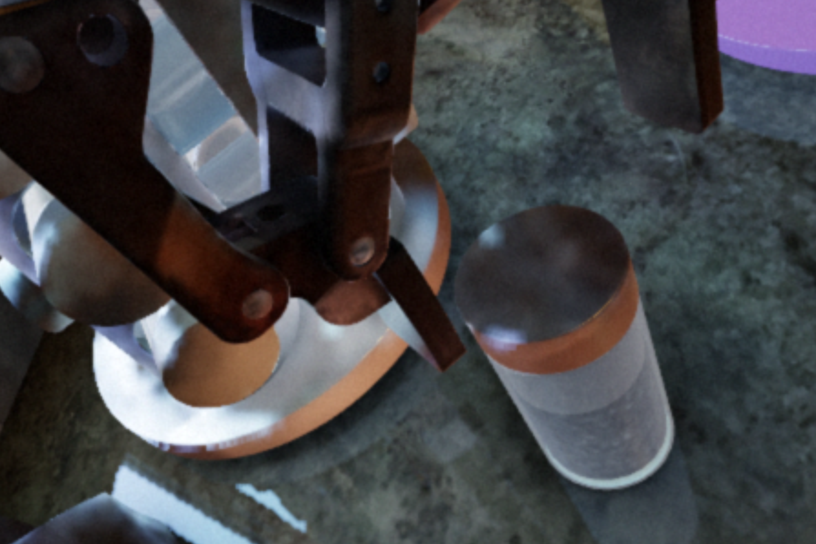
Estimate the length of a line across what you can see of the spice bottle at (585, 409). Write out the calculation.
Physical size ≈ 3.9 cm
Opposite edges: (531, 430), (662, 380)
Size in pixels = sqrt((662 - 531)^2 + (430 - 380)^2) = 140 px
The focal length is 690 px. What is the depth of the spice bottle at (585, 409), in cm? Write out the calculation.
Distance = focal length * physical size / size in pixels = 690 * 3.9 / 140 = 19.2 cm
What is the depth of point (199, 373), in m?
0.239
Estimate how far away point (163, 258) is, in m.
0.096
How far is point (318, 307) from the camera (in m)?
0.122
